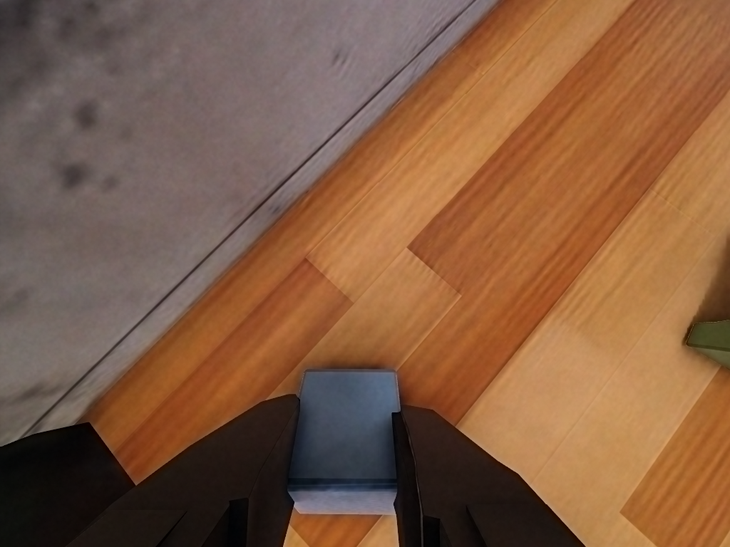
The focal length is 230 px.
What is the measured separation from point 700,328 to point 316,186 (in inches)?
6.24

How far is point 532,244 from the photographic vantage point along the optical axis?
0.093 m

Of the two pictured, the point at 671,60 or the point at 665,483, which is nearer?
the point at 665,483

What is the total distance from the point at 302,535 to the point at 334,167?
141 millimetres

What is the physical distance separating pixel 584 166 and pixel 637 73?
55 millimetres

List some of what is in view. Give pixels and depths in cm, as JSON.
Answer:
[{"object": "blue block", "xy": [361, 444], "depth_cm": 5.5}]

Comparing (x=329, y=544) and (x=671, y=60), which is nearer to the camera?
(x=329, y=544)

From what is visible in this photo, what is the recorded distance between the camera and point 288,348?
0.089 meters

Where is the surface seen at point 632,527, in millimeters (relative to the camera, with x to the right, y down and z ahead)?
(94, 89, 79)

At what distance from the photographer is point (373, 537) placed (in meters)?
0.079

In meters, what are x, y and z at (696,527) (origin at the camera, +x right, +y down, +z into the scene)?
(0.116, 0.089, 0.079)

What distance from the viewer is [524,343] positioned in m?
0.088

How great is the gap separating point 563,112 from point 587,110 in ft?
0.035

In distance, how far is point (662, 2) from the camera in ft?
0.356

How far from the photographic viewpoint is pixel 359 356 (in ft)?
0.288

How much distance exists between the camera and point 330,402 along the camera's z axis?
0.063 metres

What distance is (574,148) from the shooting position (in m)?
0.099
